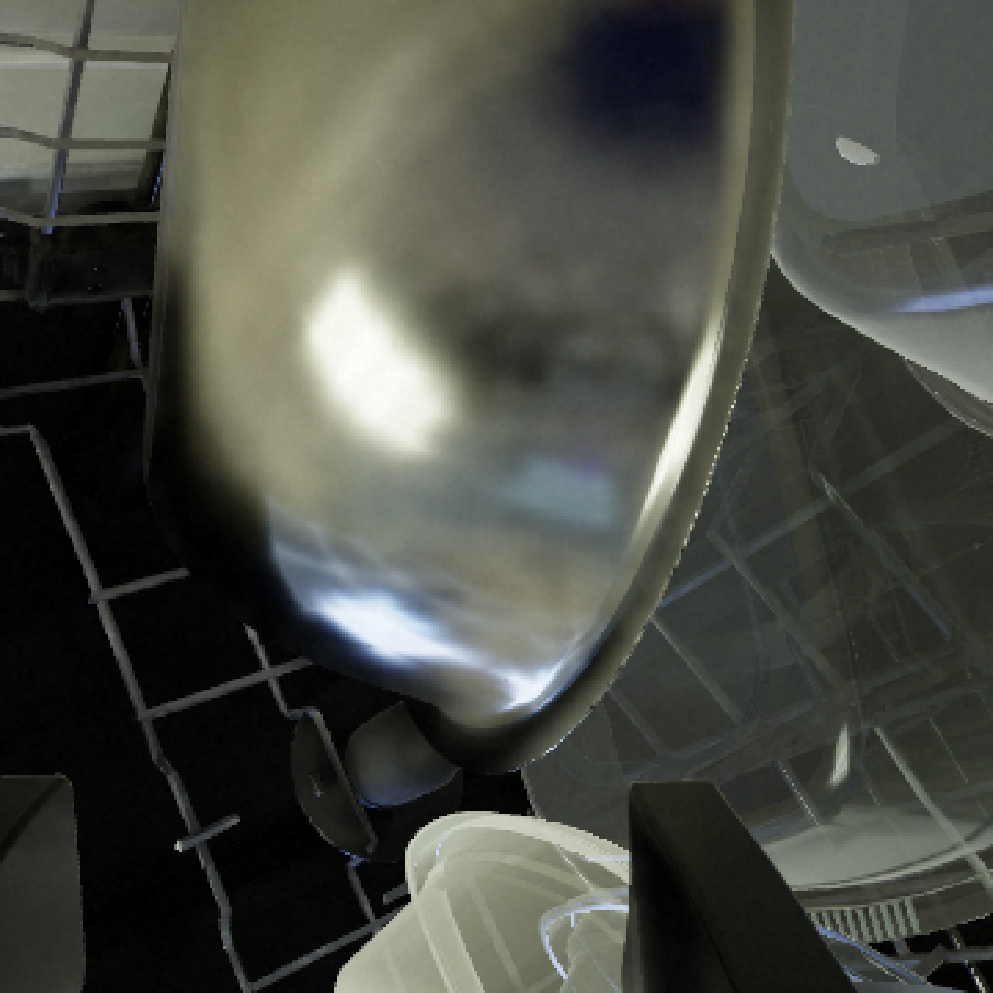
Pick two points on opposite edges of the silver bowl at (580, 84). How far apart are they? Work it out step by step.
Real span ~ 12.0 cm
Opposite edges: (162, 186), (772, 239)
Span in pixels = sqrt((772 - 162)**2 + (239 - 186)**2) = 612 px
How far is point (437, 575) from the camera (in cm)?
21.2
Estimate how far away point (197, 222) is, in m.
0.201
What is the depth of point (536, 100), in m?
0.177
